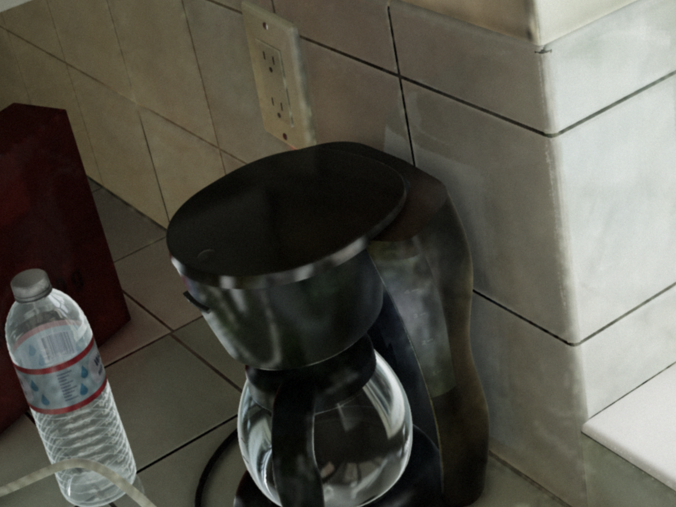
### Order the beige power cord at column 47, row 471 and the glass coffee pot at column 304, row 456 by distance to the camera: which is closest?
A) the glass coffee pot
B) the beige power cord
A) the glass coffee pot

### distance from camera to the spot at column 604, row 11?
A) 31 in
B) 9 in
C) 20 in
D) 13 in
A) 31 in

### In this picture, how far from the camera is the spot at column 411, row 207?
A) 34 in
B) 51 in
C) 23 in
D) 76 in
A) 34 in

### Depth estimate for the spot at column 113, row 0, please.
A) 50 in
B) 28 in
A) 50 in

